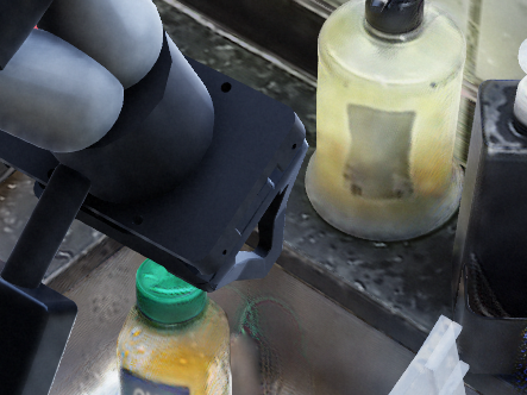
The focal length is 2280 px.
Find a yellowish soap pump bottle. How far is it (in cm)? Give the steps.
Position in the image: (362, 139)
Edges: (316, 117), (456, 122)
Span in the image = √((456 − 316)² + (122 − 117)²) = 140 px
Actual span ≈ 7.5 cm
Depth = focal length × actual span / span in the image = 2280 × 7.5 / 140 = 122.1 cm
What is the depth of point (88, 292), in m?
1.27
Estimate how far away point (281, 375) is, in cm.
131.8
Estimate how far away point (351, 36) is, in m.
1.18
